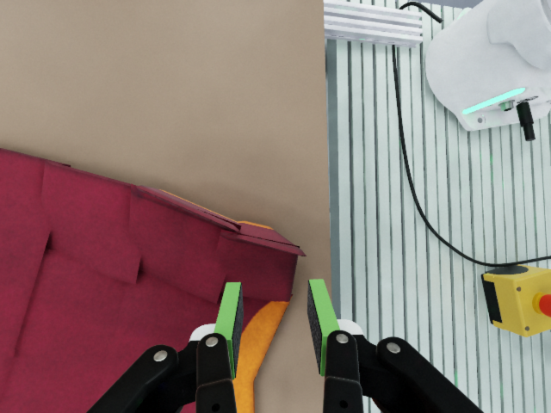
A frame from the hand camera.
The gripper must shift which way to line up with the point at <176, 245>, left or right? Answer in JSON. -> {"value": "left"}
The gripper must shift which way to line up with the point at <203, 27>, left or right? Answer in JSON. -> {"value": "left"}
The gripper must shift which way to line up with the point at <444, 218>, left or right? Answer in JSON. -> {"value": "right"}
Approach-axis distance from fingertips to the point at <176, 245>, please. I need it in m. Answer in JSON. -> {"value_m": 0.049}
